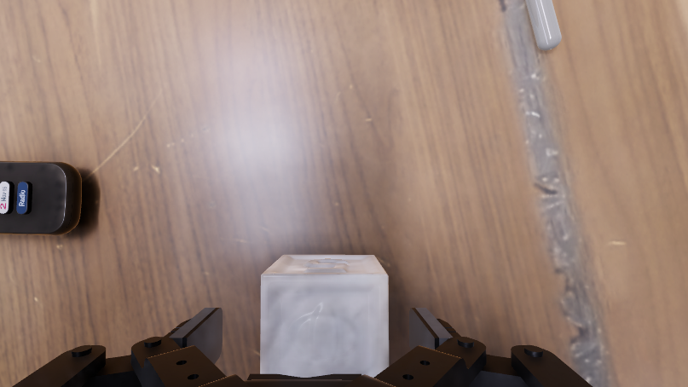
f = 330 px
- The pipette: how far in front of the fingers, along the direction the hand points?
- 22 mm
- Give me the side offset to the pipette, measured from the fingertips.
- 122 mm right
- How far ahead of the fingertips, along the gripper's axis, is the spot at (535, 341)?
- 32 mm
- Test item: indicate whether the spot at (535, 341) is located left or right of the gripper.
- Right
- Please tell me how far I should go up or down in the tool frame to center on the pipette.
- 170 mm up
